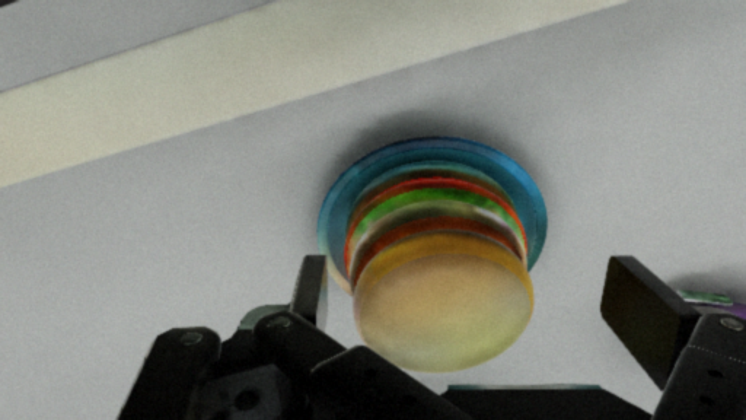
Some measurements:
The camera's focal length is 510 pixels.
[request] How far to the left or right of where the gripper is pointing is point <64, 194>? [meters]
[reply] left 0.168
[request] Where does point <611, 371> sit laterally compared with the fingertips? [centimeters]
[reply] right 10.6
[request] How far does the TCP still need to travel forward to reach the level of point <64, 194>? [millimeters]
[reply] 66
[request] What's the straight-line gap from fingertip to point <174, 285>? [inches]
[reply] 6.2
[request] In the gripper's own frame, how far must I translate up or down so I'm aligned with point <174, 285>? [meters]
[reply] down 0.047
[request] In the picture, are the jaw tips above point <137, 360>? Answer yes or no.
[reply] Yes
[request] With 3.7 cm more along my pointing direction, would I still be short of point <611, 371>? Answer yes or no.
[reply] Yes
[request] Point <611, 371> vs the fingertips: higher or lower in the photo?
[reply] Lower
